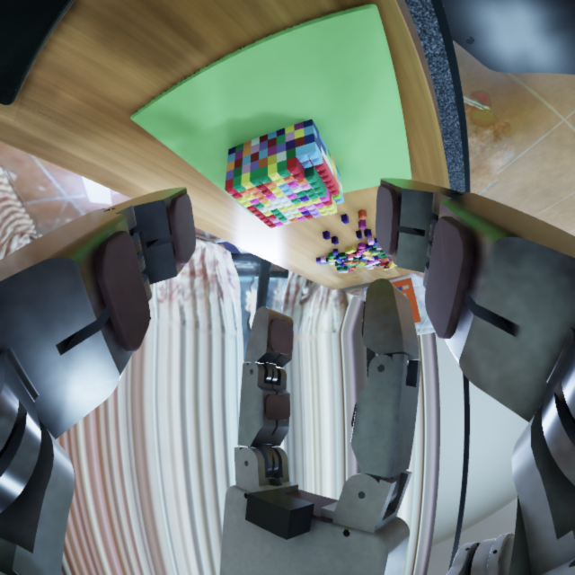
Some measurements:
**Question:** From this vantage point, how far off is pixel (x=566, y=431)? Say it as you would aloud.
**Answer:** twenty-four millimetres

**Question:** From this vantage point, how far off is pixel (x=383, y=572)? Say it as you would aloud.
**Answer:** one hundred five millimetres

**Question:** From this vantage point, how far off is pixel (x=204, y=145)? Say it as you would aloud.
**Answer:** two hundred thirty-one millimetres

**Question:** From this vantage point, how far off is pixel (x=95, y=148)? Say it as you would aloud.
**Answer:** two hundred thirteen millimetres

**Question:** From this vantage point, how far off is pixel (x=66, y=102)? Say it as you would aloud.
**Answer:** one hundred fifty-three millimetres

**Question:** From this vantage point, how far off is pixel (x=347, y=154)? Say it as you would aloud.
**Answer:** two hundred fifty-one millimetres

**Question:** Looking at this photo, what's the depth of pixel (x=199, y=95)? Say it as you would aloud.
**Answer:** one hundred seventy-six millimetres

